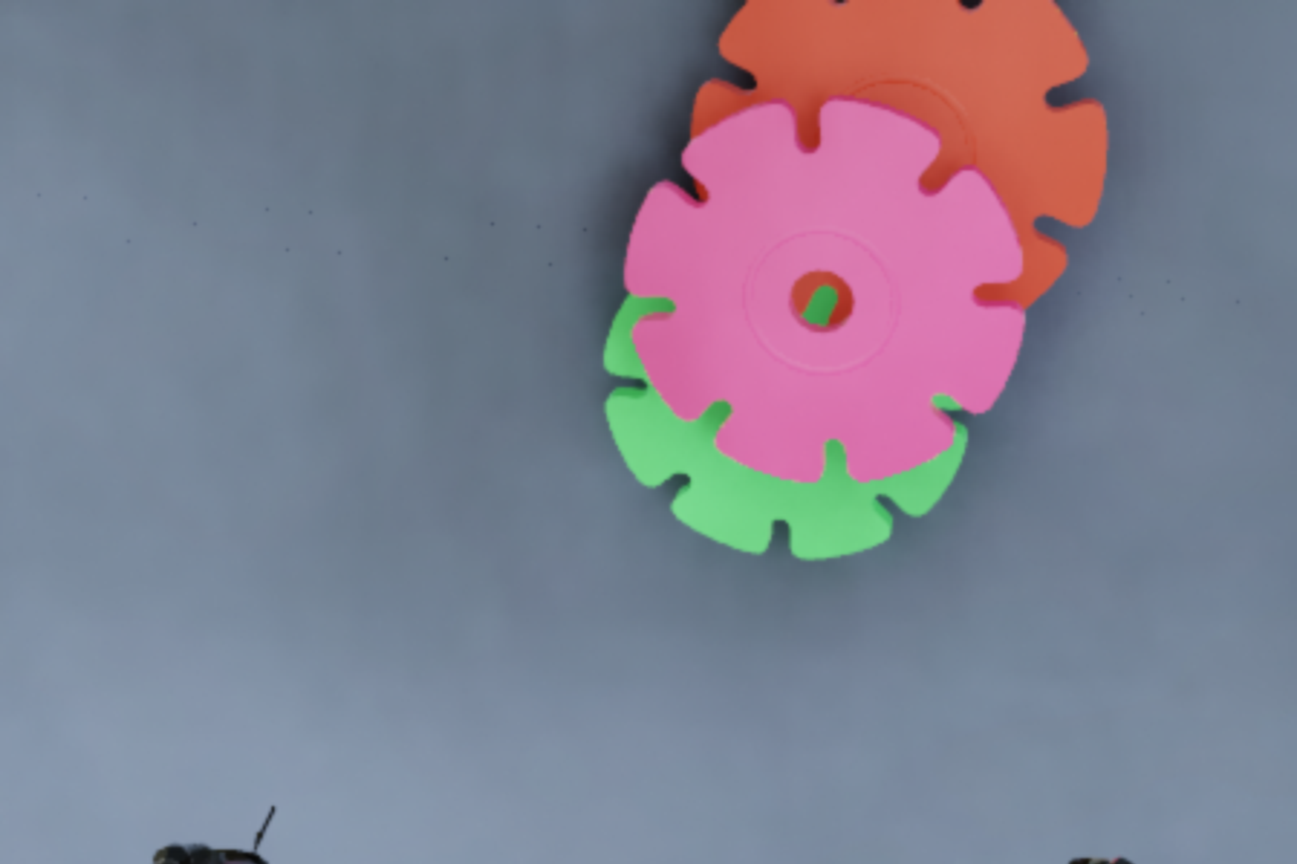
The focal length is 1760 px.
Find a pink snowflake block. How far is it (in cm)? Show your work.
Pixel: (795, 195)
Opposite edges: (681, 156), (936, 392)
Apparent span = sqrt((936 - 681)^2 + (392 - 156)^2) = 347 px
Real span ≈ 2.9 cm
Distance from the camera = focal length * real span / apparent span = 1760 * 2.9 / 347 = 14.7 cm
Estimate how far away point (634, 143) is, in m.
0.15
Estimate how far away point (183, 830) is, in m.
0.21
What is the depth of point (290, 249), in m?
0.16
